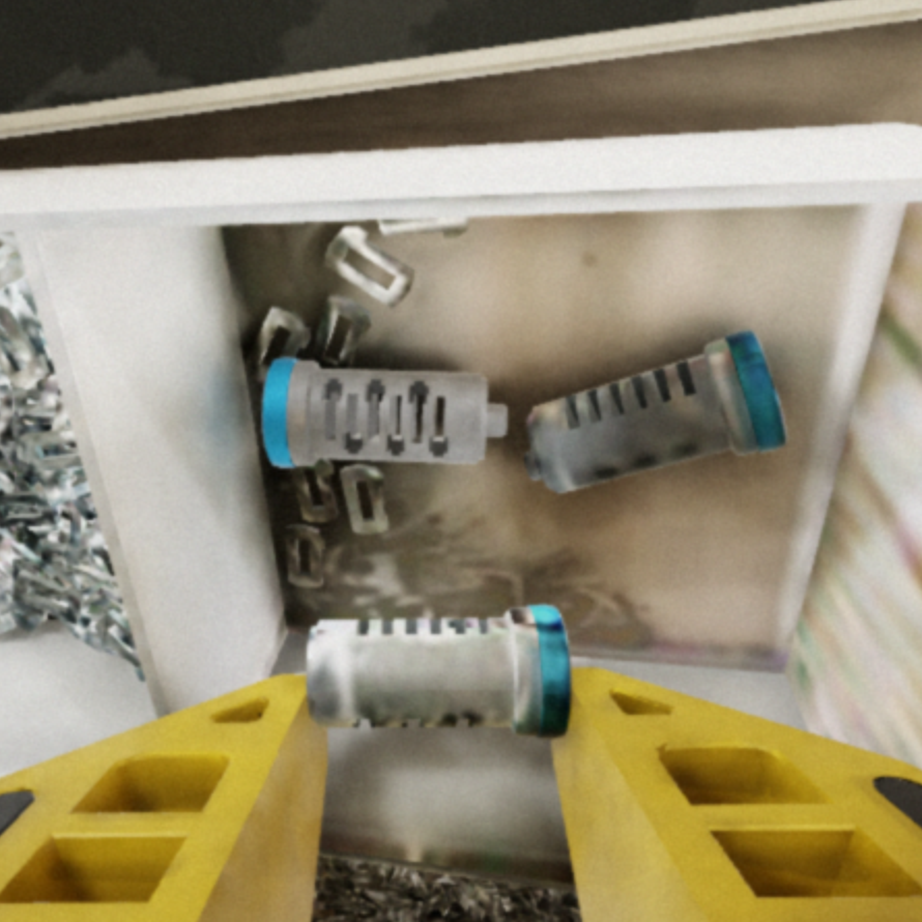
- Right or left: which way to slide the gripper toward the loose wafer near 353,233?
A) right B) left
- B
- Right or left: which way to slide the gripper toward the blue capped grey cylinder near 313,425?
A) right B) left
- B
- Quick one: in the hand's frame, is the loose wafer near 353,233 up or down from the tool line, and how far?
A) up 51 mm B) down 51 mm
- A
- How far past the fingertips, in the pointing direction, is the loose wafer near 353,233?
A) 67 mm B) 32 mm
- B
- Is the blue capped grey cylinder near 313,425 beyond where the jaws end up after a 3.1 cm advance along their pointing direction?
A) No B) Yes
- A
